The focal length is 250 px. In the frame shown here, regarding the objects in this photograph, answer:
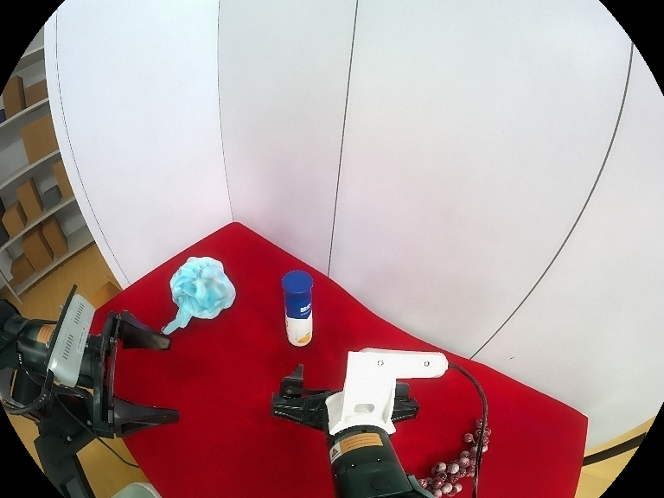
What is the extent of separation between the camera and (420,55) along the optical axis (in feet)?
0.86

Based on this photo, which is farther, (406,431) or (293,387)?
(406,431)

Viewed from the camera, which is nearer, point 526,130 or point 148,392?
point 526,130

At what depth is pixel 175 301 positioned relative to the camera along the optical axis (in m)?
0.47

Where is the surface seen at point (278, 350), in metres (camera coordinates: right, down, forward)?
(-0.105, 0.202, 0.465)

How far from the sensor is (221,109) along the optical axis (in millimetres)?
565

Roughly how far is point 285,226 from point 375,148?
13.27 inches

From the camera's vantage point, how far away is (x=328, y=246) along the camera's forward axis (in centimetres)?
58.0

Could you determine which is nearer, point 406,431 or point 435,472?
point 435,472

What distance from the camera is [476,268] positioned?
1.251ft

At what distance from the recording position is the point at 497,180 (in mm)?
294

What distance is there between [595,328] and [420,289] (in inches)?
14.81

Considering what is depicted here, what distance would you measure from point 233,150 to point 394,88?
47.8 cm

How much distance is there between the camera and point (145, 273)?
0.59m

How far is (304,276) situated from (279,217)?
0.29m

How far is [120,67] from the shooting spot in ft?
0.97

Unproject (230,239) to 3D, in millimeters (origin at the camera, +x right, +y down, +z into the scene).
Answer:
(-304, -27, 713)
